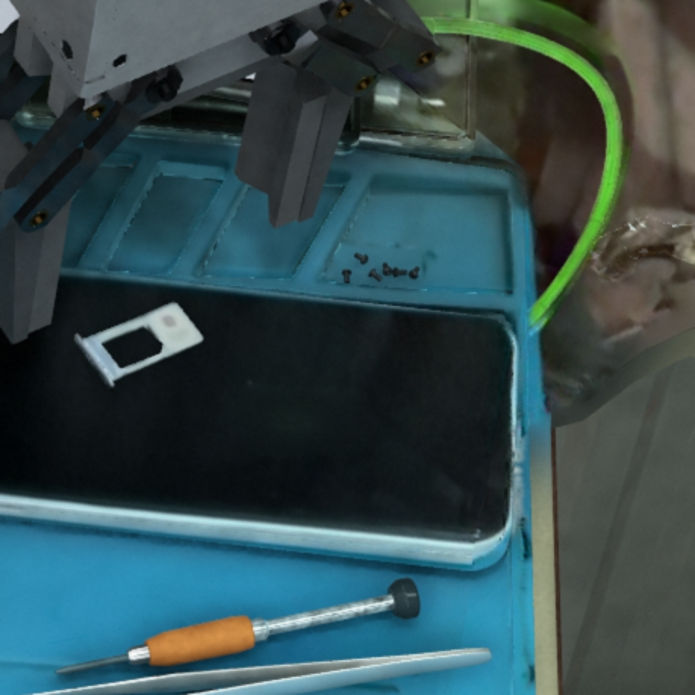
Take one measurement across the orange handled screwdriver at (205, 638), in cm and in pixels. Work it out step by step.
Real size ≈ 9.7 cm
Edges: (60, 667), (419, 596)
Size in the image = √((419 − 60)² + (667 − 596)²) = 366 px
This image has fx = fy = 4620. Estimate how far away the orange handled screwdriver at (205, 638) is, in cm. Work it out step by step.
Distance from the camera = focal length × real size ÷ size in the image = 4620 × 9.7 ÷ 366 = 122.4 cm
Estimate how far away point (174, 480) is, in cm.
123.4
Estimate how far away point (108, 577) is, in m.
1.227
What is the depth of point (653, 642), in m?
2.200
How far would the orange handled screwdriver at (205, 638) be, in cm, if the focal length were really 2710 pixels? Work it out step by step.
Distance from the camera = focal length × real size ÷ size in the image = 2710 × 9.7 ÷ 366 = 71.8 cm
